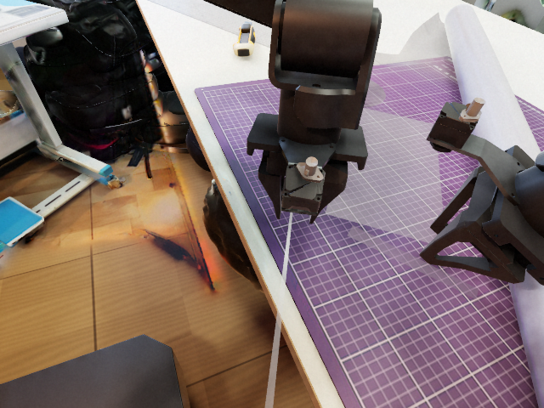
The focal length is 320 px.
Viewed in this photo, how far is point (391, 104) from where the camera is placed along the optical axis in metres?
0.570

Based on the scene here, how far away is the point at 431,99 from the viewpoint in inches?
23.28

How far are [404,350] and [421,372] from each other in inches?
0.79

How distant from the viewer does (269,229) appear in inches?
14.11

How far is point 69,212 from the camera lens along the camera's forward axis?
1401mm

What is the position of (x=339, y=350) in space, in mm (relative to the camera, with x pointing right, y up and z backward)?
(59, -127, -274)

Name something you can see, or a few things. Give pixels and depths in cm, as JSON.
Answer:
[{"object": "thin clear plastic strip", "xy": [273, 375], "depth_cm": 25.6}]

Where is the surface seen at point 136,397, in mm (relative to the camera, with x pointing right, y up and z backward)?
(-321, -457, -747)

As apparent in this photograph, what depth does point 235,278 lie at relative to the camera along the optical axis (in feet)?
4.074

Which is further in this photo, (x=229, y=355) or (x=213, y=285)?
(x=213, y=285)

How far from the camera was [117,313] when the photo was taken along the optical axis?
1.118 m

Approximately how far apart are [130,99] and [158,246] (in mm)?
733

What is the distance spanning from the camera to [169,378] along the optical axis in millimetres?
778

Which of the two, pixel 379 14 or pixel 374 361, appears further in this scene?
pixel 374 361

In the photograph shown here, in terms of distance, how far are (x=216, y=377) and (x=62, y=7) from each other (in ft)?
5.090

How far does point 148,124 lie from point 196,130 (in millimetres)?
1282

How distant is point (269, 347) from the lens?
3.530 ft

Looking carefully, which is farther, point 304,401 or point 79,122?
point 79,122
